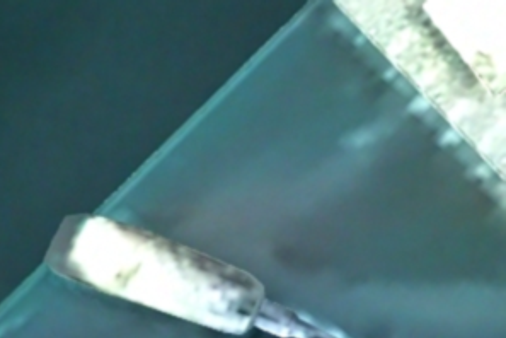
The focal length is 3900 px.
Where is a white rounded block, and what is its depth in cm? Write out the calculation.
Location: (118, 258)
Endpoints: (53, 237), (309, 322)
Apparent span = sqrt((309 - 53)**2 + (322 - 237)**2) = 270 px
True span ~ 7.7 cm
Distance from the camera = focal length * true span / apparent span = 3900 * 7.7 / 270 = 111.2 cm
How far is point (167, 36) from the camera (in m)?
1.403
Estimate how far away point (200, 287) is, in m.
1.100
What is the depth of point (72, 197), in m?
1.374
